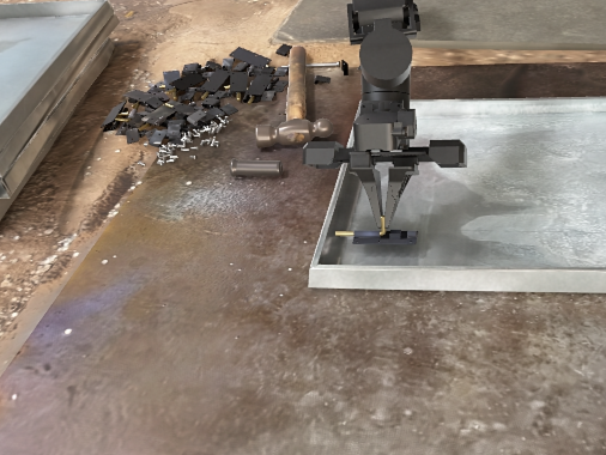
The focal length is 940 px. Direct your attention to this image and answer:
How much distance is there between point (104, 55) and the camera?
172.0 cm

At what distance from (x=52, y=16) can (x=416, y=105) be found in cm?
75.6

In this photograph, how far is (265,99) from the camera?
149.5cm

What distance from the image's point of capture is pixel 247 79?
155.5 cm

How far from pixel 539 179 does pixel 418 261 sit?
225 millimetres

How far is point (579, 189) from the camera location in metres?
1.171

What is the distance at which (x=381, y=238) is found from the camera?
110.8 cm

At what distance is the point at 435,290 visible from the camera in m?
1.043

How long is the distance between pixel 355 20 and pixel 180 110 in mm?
444

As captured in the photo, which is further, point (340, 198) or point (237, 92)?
point (237, 92)

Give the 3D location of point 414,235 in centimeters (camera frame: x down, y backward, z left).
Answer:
(0.9, -109.7, -13.0)

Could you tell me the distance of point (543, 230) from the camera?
3.641 ft

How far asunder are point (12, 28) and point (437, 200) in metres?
0.915

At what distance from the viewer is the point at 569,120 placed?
1316 mm

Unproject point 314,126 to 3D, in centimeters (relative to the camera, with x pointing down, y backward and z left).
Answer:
(-14.5, -135.1, -1.6)

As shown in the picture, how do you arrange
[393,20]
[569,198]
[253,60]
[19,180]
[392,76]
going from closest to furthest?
1. [392,76]
2. [393,20]
3. [569,198]
4. [19,180]
5. [253,60]

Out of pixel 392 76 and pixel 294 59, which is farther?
pixel 294 59
